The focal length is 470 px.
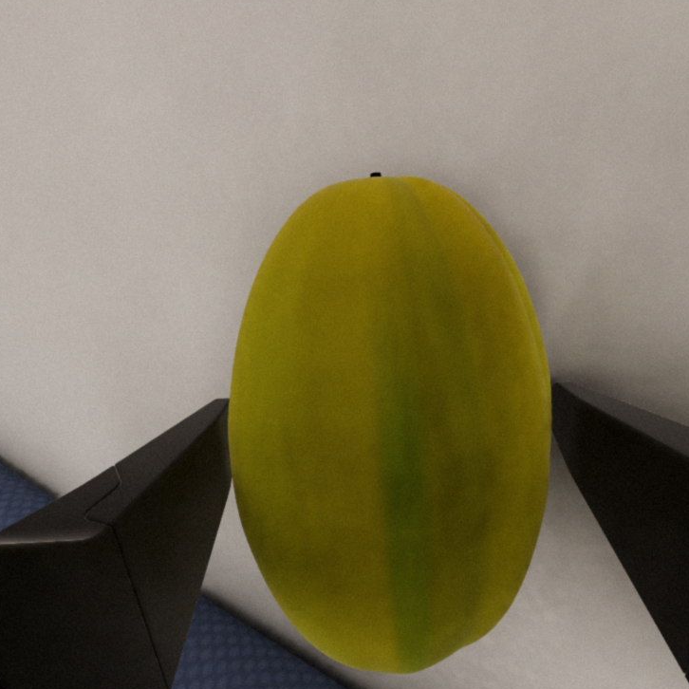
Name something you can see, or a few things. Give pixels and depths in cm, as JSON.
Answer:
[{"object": "yellow starfruit", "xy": [408, 293], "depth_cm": 7.2}]

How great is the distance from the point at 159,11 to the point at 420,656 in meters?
0.18

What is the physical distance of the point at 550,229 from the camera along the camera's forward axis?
110mm

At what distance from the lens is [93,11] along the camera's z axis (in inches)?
6.20

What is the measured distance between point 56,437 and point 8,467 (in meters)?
0.06

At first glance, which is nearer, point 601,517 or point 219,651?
point 601,517

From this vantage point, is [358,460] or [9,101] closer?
[358,460]

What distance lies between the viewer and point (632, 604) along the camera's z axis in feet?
0.40

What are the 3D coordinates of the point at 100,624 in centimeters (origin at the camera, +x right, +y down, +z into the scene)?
(-3.1, 3.6, 6.0)

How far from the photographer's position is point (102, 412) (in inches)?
8.17

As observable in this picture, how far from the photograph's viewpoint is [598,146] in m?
0.10

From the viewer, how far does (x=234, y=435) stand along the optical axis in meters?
0.08

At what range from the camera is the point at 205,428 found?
93mm

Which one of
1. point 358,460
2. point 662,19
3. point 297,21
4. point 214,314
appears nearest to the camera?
point 358,460

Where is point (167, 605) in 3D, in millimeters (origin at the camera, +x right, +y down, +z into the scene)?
(-29, 43, 77)

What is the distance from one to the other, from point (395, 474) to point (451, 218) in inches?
1.71

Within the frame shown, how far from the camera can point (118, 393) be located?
0.20m

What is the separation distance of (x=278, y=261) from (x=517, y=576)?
72 mm
